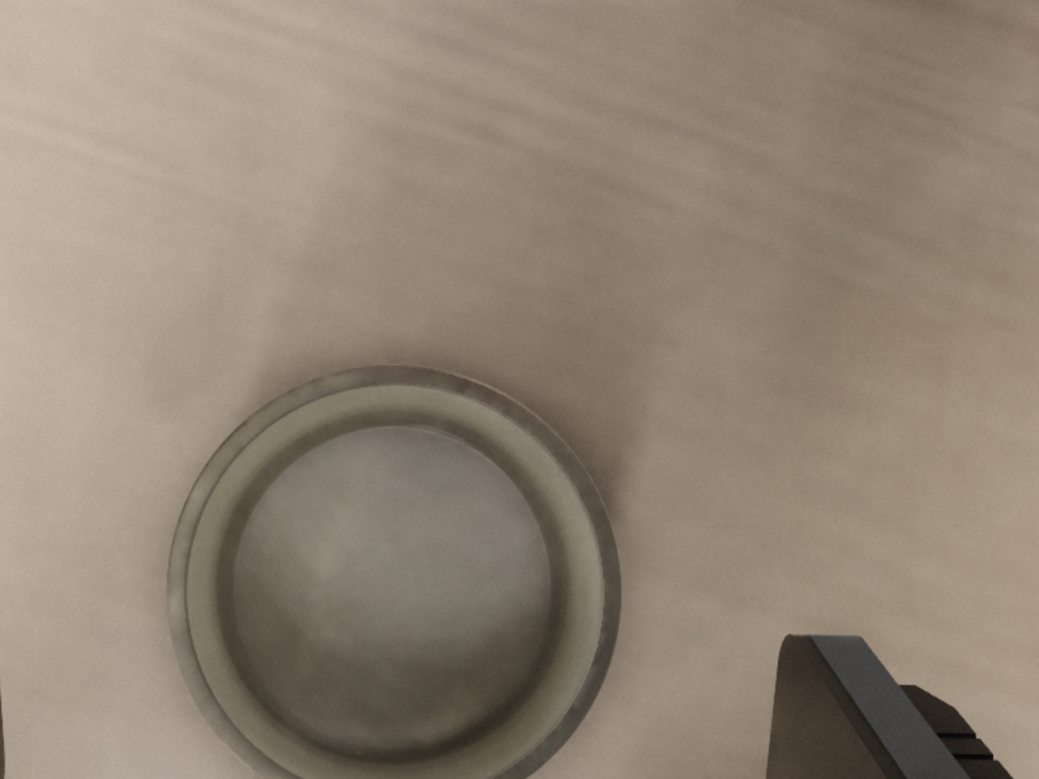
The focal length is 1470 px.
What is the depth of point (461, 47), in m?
0.22
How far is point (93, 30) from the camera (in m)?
0.22
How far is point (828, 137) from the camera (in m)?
0.22
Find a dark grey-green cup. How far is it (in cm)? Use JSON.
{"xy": [414, 543], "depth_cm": 21.3}
